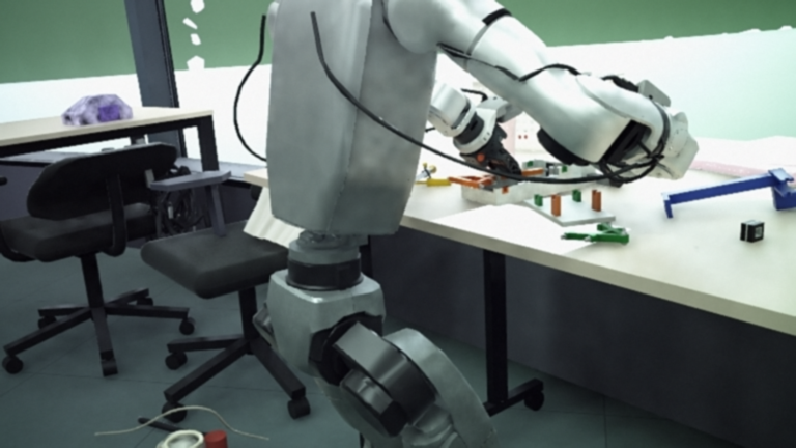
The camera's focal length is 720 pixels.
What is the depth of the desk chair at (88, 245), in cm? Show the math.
True size ≈ 69.6 cm
Edges: (79, 155), (101, 370)
Size in the image = √((101 − 79)² + (370 − 155)²) = 216 px
Distance from the camera = focal length × true size / size in the image = 720 × 69.6 / 216 = 232.0 cm
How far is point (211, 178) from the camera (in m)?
2.113
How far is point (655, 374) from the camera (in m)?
1.860
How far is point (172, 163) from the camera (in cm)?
236.0
